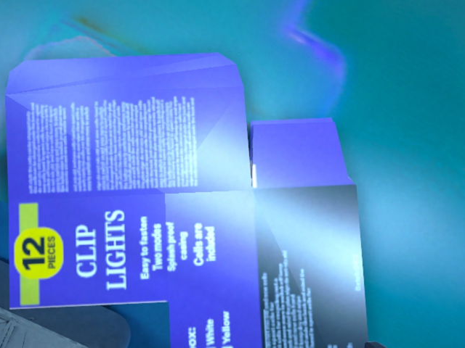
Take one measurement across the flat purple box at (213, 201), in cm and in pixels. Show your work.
Real span ≈ 13.6 cm
Edge pixels: (8, 206), (357, 198)
Span in the image = √((357 − 8)² + (206 − 198)²) = 349 px
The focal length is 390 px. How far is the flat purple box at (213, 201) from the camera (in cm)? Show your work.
Distance = focal length × real span ÷ span in the image = 390 × 13.6 ÷ 349 = 15.2 cm
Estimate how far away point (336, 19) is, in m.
0.164
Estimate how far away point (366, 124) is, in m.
0.163
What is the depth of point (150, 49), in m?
0.163
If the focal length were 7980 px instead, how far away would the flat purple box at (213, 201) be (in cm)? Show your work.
Distance = focal length × real span ÷ span in the image = 7980 × 13.6 ÷ 349 = 311.0 cm
